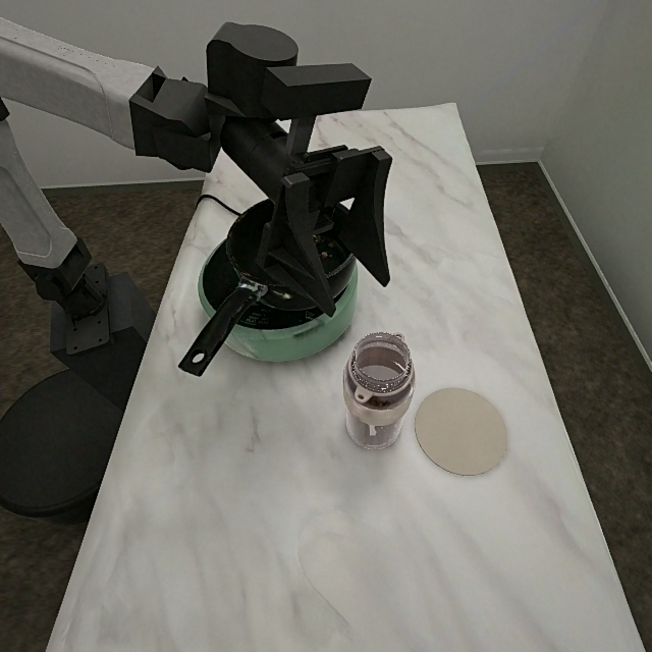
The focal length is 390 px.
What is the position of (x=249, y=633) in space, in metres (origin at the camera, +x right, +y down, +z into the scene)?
(-0.086, 0.342, 0.439)

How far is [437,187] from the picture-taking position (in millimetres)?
861

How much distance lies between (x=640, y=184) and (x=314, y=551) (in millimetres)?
1573

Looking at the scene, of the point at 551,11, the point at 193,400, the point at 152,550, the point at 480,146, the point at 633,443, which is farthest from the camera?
the point at 480,146

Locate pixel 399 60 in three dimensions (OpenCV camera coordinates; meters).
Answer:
(0.302, -1.086, 1.612)

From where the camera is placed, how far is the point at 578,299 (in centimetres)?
155.3

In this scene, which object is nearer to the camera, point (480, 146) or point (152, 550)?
point (152, 550)

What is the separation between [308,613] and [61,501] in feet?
2.893

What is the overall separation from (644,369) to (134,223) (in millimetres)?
2220

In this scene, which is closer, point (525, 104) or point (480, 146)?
point (525, 104)

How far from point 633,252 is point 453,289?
111.0 cm

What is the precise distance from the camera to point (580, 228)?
1.678 m

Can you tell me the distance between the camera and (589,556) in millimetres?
463

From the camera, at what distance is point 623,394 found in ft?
4.335

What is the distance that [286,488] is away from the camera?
52.4 cm

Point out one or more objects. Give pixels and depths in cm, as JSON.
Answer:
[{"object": "clear bottle", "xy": [372, 395], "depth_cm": 40.6}, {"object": "cream round coaster", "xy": [439, 428], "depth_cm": 55.5}]

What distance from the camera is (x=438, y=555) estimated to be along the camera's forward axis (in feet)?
1.546

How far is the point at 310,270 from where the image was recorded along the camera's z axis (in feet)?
1.131
